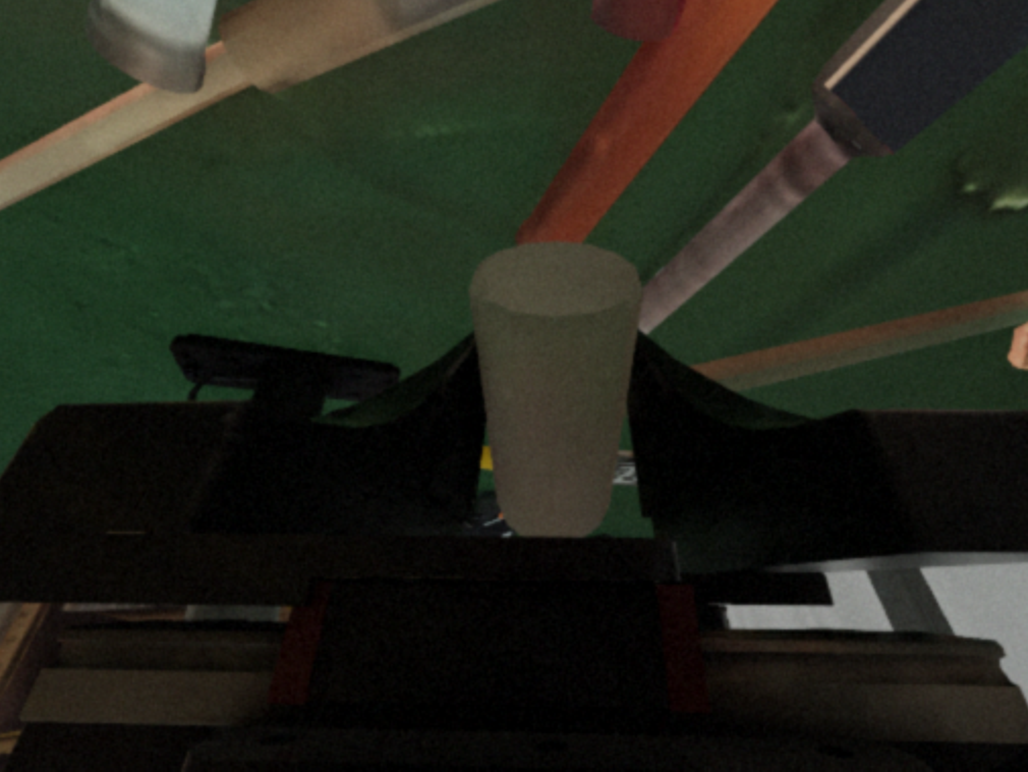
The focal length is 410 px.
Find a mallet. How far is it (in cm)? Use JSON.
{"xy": [542, 432], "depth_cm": 12.2}
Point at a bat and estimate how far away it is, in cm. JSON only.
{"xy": [870, 117], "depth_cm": 22.6}
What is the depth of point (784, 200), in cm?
26.7
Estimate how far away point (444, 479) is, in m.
0.10
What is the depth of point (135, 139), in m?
0.22
